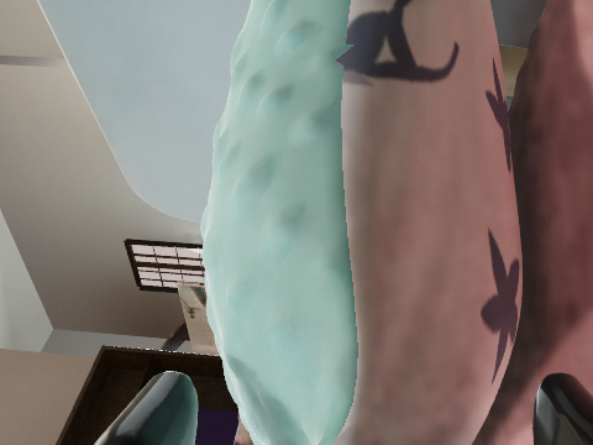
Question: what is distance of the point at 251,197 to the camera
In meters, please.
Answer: roughly 0.150 m

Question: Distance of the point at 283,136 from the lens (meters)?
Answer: roughly 0.157 m

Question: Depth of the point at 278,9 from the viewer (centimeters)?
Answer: roughly 18.6 cm

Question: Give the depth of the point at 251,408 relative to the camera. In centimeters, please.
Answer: roughly 15.6 cm

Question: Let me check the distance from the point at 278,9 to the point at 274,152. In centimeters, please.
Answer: roughly 5.3 cm

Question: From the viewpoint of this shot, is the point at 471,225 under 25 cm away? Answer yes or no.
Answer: yes

